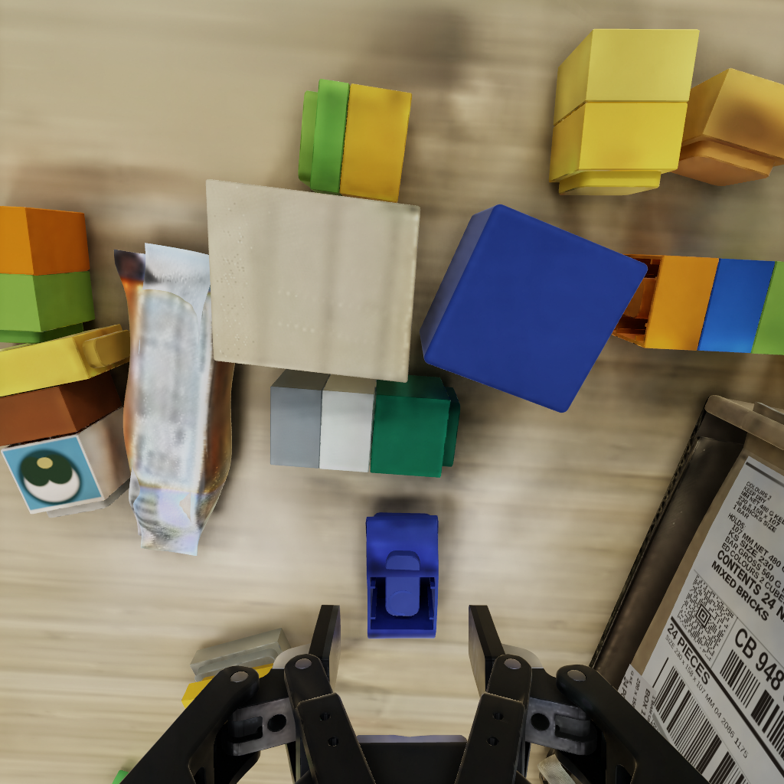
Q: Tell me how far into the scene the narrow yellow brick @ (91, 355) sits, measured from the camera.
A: 175 mm
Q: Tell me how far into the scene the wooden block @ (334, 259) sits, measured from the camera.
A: 143 mm
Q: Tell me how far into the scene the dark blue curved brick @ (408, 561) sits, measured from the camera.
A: 204 mm
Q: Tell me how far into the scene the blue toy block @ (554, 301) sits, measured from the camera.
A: 147 mm
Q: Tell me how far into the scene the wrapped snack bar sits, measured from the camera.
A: 188 mm
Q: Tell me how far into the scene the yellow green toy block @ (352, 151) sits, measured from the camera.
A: 153 mm
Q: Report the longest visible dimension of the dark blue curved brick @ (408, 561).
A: 55 mm
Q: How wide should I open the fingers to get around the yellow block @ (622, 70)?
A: 43 mm
